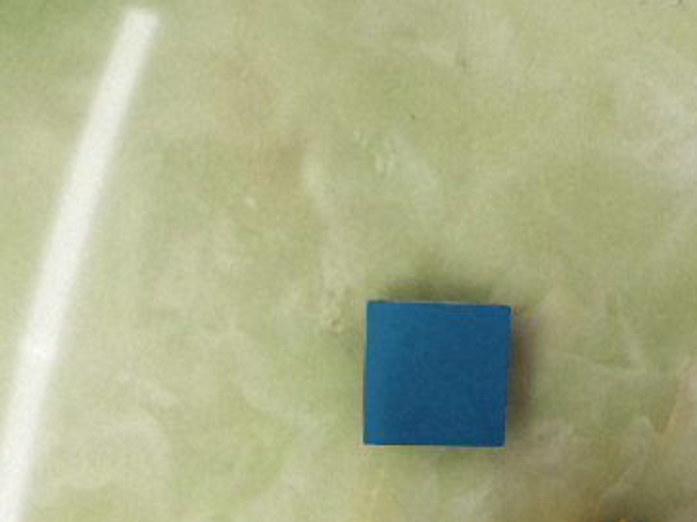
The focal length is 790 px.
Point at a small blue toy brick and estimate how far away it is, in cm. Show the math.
Position in the image: (450, 394)
Edge pixels: (433, 445), (437, 301)
Apparent span = sqrt((437 - 433)^2 + (445 - 301)^2) = 144 px
Actual span ≈ 3.2 cm
Depth = focal length * actual span / apparent span = 790 * 3.2 / 144 = 17.6 cm
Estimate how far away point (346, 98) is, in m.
0.19
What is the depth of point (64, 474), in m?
0.20
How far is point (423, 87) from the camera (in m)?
0.19
